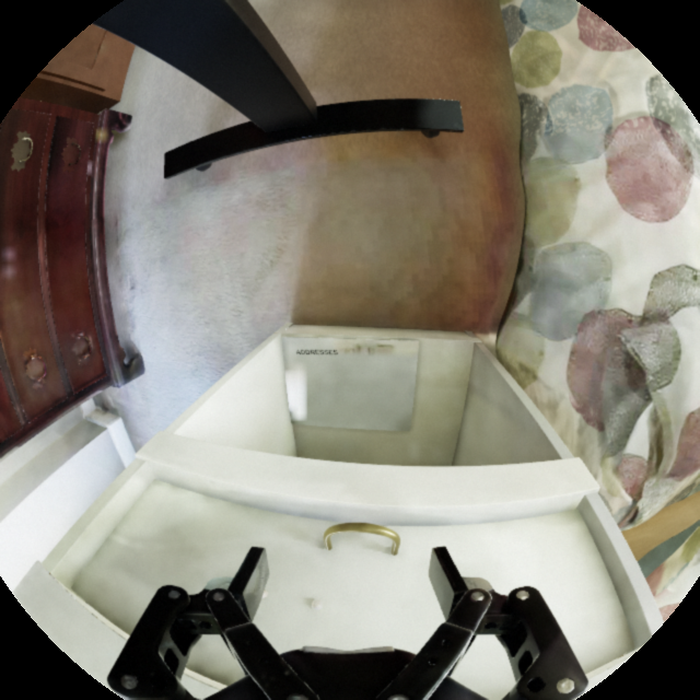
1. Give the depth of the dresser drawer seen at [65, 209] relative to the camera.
409 millimeters
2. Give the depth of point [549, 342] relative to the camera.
327 millimeters
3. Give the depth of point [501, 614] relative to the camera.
65 millimeters
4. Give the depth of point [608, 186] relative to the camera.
194 millimeters
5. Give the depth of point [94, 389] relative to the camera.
591 millimeters
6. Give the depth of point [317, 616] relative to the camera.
120 millimeters
